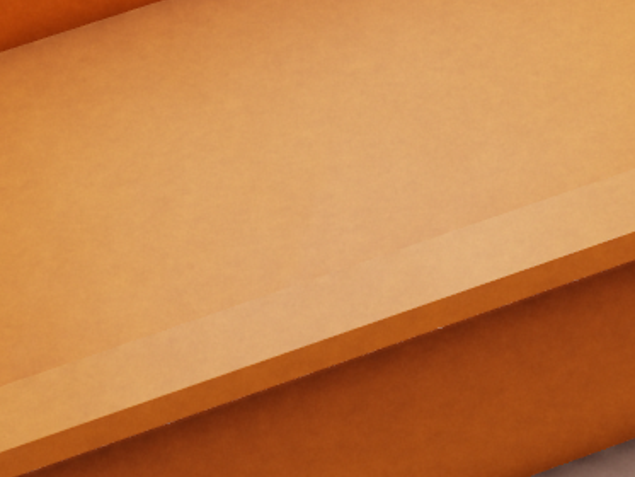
1. distance from camera to the surface at <594, 266>? (Unit: m)
Seen from the camera, the surface at <594, 266> lies at a depth of 0.665 metres.
2. Compute the depth of the surface at <29, 53> in camera coordinates. (Unit: m)
From the lens, the surface at <29, 53> is about 0.897 metres away.
3. What's the z-distance of the surface at <174, 132> from the camera? (Unit: m)
In camera coordinates, the surface at <174, 132> has a depth of 0.850 metres.
4. Taking depth into account, what's the distance between the surface at <97, 465> and the surface at <29, 53>? (Unit: m)
The distance from the surface at <97, 465> to the surface at <29, 53> is 0.258 metres.
5. What is the depth value of the surface at <97, 465>? (Unit: m)
Relative to the camera, the surface at <97, 465> sits at a depth of 0.665 metres.
6. Depth estimate for the surface at <234, 314>, please. (Unit: m)
The depth of the surface at <234, 314> is 0.662 metres.
